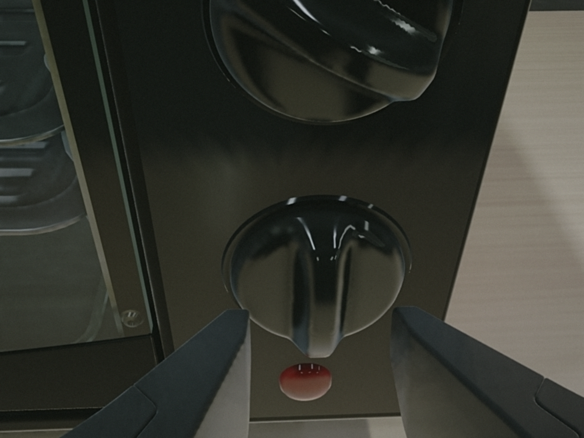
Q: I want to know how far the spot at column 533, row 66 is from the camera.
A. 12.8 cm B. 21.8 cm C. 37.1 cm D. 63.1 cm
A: C
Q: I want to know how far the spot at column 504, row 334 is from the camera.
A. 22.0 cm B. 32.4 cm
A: A
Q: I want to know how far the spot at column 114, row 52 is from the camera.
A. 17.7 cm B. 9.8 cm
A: B
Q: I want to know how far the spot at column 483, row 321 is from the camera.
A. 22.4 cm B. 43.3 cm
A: A
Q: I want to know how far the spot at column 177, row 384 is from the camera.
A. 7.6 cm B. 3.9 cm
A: A
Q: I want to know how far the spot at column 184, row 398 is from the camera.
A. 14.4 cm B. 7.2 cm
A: B
